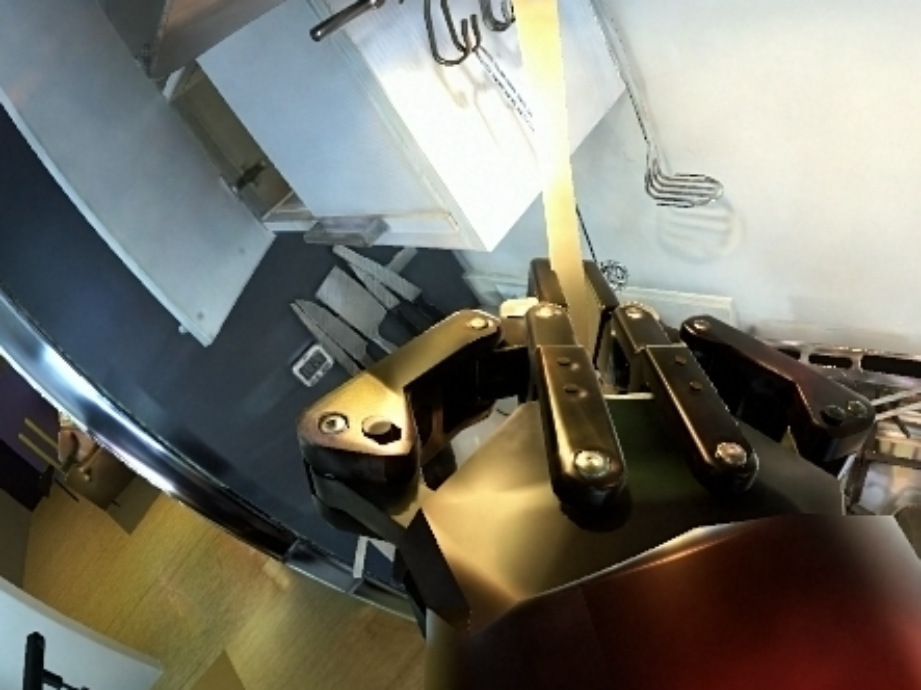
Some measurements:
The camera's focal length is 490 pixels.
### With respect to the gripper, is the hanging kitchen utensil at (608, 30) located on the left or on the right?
right

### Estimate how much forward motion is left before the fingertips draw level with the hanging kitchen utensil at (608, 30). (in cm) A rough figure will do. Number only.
32

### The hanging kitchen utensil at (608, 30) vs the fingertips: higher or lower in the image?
higher

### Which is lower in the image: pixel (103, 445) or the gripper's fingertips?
pixel (103, 445)

